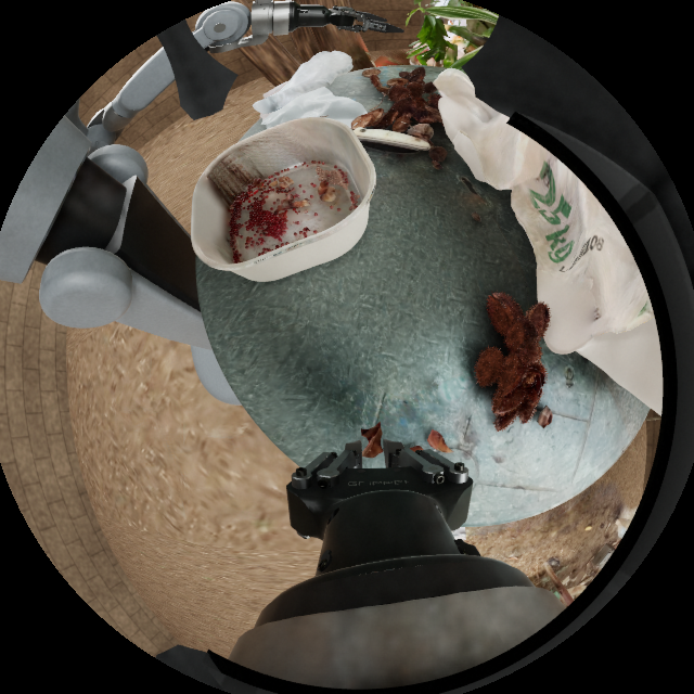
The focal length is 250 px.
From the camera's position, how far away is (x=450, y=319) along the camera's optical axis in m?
0.26

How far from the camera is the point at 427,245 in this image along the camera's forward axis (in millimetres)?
271

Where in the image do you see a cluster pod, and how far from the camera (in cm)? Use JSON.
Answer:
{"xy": [535, 394], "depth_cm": 19.8}

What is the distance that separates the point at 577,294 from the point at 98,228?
1.717 ft

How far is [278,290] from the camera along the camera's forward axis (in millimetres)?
289

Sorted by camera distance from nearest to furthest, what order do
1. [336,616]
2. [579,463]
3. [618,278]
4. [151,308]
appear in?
[336,616] → [618,278] → [579,463] → [151,308]

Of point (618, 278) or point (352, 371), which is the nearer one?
point (618, 278)

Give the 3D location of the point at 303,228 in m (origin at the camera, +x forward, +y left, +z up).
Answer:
(0.290, 0.055, 0.149)

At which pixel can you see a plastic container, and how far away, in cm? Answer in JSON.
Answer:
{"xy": [228, 249], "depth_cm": 29.4}

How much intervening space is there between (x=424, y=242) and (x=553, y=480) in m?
0.35

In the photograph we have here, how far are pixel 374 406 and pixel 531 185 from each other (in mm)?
339

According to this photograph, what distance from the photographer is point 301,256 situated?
0.24 meters

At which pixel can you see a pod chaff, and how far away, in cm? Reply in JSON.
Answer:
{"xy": [369, 433], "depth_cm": 21.6}

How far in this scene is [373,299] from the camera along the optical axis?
0.27 meters

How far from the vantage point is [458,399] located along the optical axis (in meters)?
0.25

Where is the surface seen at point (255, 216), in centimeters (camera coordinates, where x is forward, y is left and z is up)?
(29.9, 12.6, 18.0)

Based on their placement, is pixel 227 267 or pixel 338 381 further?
pixel 338 381

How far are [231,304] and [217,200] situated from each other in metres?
0.16

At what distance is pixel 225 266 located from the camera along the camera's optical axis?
0.21 m

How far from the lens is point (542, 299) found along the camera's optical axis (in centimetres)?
21.9

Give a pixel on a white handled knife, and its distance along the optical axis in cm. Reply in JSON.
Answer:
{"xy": [361, 133], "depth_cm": 28.5}
